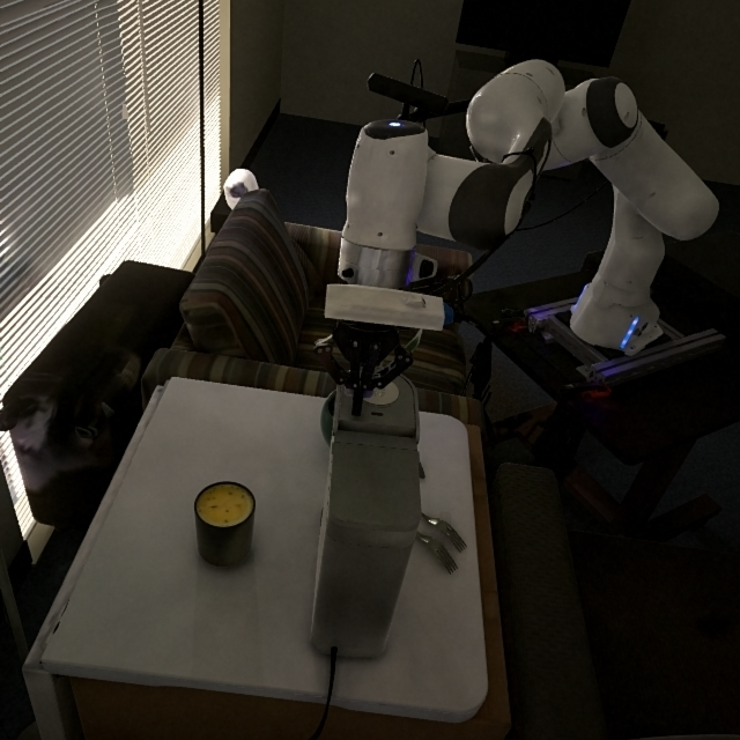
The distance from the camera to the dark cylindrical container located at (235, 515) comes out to 38.7 inches.
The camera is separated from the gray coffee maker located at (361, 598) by 33.3 inches.
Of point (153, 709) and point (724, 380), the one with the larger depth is point (724, 380).
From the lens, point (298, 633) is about 37.6 inches away.
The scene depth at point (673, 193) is 47.0 inches.
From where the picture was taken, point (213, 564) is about 40.0 inches away.
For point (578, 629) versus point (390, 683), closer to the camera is point (390, 683).
